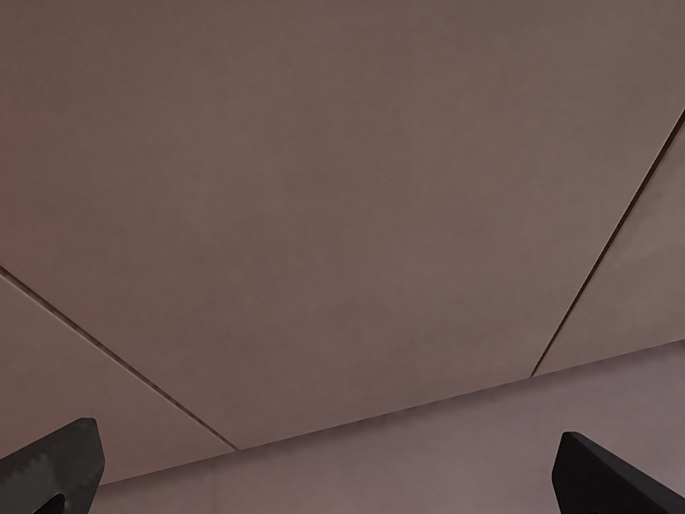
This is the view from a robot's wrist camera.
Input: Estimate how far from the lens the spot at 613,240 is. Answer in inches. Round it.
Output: around 16 in
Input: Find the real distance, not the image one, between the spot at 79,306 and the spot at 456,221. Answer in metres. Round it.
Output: around 0.26 m
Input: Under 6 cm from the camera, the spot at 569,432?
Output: no
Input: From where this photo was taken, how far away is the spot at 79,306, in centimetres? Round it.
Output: around 32 cm
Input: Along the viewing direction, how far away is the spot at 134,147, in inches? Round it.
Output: around 9 in
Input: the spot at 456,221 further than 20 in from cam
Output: no
